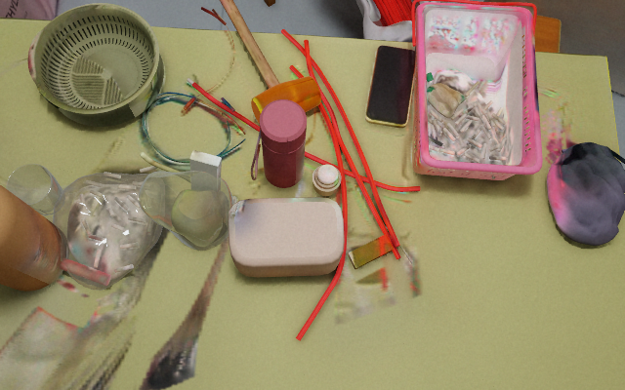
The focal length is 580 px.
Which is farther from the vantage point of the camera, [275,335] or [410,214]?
[410,214]

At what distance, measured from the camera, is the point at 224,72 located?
1.122 meters

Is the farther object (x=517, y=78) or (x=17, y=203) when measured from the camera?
(x=517, y=78)

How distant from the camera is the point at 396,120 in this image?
109.0cm

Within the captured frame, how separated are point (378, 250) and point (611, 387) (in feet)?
1.456

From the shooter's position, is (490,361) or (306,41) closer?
(490,361)

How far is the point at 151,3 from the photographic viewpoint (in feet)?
5.711

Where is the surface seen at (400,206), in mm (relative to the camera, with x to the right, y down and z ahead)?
(159, 20, 1049)

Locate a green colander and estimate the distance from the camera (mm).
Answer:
(101, 65), 1107 mm

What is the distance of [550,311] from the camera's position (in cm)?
99.8

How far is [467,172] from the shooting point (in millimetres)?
1025

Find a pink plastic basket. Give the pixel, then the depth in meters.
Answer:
[499, 40], 1.119 meters

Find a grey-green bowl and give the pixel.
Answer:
(111,120)

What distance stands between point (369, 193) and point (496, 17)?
16.00 inches

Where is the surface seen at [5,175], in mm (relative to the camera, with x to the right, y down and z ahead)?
(-548, -36, 1037)

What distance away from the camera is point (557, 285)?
1014 mm

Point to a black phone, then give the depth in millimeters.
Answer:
(391,103), 1101 millimeters

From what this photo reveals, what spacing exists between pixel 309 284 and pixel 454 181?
329 millimetres

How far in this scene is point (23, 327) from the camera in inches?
37.54

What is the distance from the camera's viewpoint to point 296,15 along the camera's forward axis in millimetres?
1749

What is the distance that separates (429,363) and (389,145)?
1.294ft
